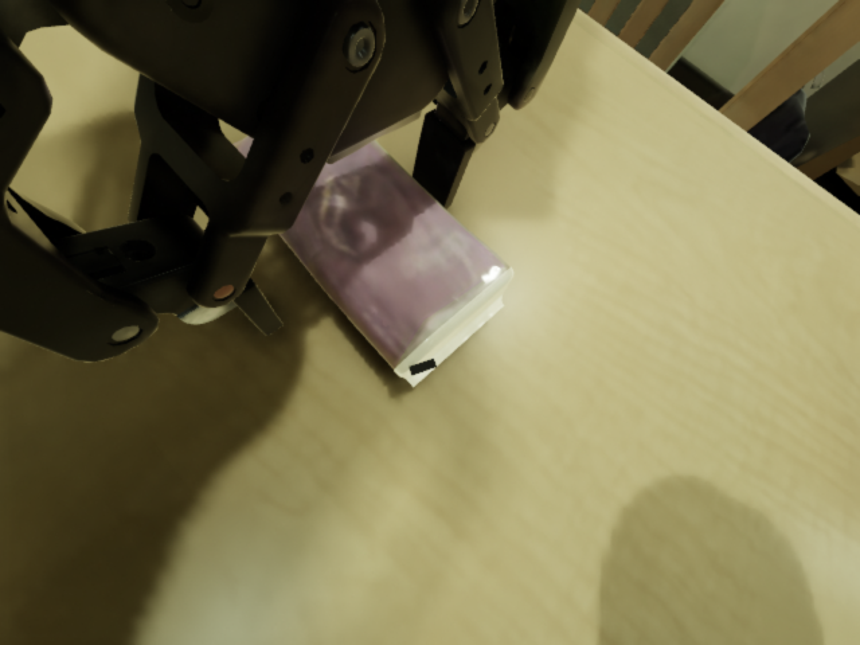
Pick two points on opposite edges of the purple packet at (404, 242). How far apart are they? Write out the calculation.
Real size ≈ 5.7 cm
Opposite edges: (337, 304), (443, 208)
Apparent size = √((443 − 337)² + (304 − 208)²) = 143 px
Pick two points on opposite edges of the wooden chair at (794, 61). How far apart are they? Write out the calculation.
Real size ≈ 4.0 cm
Opposite edges: (783, 49), (811, 80)
Apparent size = √((811 − 783)² + (80 − 49)²) = 42 px
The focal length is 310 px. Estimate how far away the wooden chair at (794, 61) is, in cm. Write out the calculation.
Depth = focal length × real size ÷ apparent size = 310 × 4.0 ÷ 42 = 29.5 cm
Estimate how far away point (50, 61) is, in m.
0.133
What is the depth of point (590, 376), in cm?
13.9
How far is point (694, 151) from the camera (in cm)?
20.4
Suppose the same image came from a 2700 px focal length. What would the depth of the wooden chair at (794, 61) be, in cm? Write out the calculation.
Depth = focal length × real size ÷ apparent size = 2700 × 4.0 ÷ 42 = 257.1 cm
